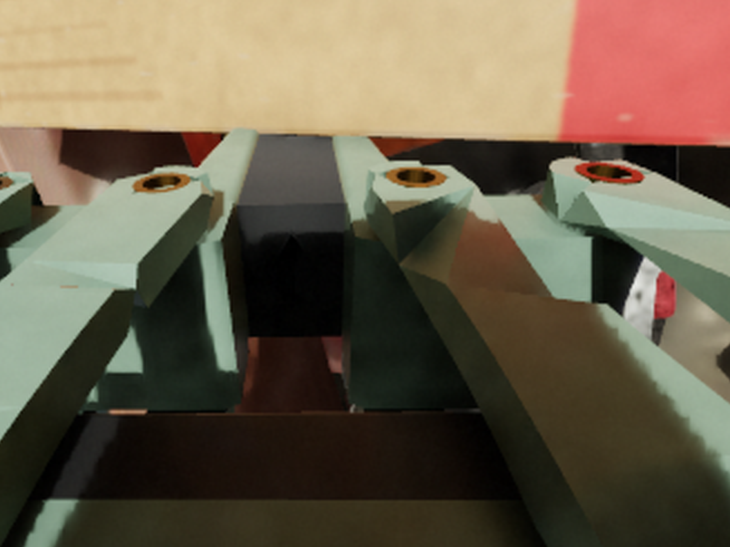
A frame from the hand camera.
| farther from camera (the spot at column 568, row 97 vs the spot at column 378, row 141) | the spot at column 378, row 141 |
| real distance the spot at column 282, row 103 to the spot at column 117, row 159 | 105 mm |
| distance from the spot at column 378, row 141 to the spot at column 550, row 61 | 89 mm |
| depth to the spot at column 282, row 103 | 77 mm |
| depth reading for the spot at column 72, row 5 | 79 mm |
